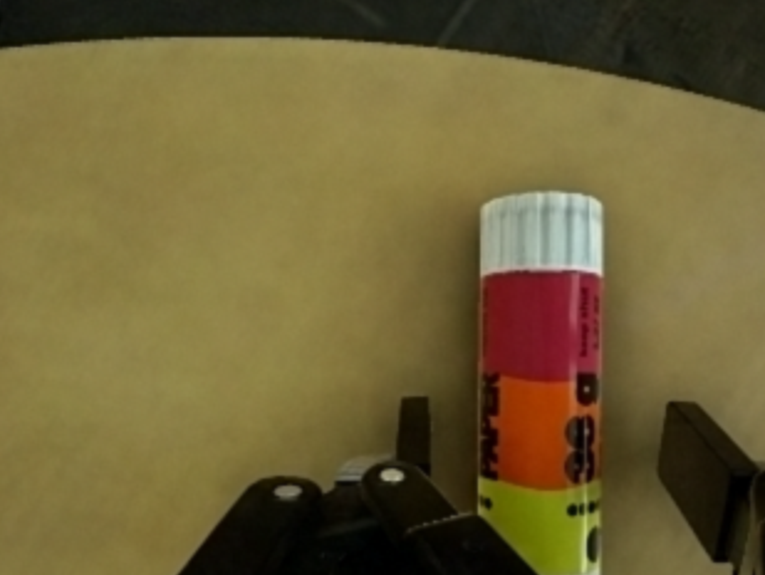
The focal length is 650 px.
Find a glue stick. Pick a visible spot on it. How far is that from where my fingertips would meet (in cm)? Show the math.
Where the fingertips would meet: at (541, 426), depth ≈ 17.0 cm
Glue stick: at (545, 373), depth ≈ 14.5 cm
Forward = object depth − fingertip depth = 14.5 − 17.0 = -2.5 cm
Right of the fingertips ≈ -0.3 cm
Down from the fingertips ≈ -1.4 cm
Distance = √(forward² + right² + down²) = √((-2.5)² + (-0.3)² + (-1.4)²) = 2.9 cm
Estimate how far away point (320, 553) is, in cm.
11.2
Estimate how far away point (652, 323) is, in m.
0.17
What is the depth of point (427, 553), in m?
0.09
